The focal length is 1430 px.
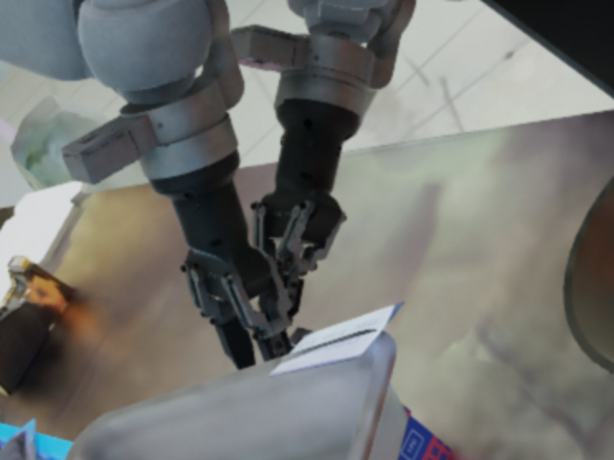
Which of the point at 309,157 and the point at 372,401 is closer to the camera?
the point at 372,401

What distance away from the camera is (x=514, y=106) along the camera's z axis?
291.0 centimetres

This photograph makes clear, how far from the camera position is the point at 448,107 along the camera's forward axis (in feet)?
10.112

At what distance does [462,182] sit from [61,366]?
1.933 feet

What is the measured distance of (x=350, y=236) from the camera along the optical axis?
1401 mm

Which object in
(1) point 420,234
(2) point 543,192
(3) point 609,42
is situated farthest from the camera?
(3) point 609,42

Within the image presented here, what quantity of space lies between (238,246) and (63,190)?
973mm

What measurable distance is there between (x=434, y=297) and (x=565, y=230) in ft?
0.435

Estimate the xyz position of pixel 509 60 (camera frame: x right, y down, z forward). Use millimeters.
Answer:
(422, -356, 3030)

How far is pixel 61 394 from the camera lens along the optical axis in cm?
162.5

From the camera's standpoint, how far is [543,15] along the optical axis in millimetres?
1439

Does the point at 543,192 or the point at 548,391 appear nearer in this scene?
the point at 548,391

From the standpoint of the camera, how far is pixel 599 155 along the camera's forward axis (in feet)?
3.963

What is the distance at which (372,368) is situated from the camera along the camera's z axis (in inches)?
25.48

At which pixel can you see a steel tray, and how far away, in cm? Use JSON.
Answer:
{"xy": [302, 452], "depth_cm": 68.5}

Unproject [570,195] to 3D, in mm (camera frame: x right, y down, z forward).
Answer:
(218, -29, 1203)

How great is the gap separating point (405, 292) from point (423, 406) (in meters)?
0.144

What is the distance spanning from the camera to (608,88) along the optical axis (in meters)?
1.567
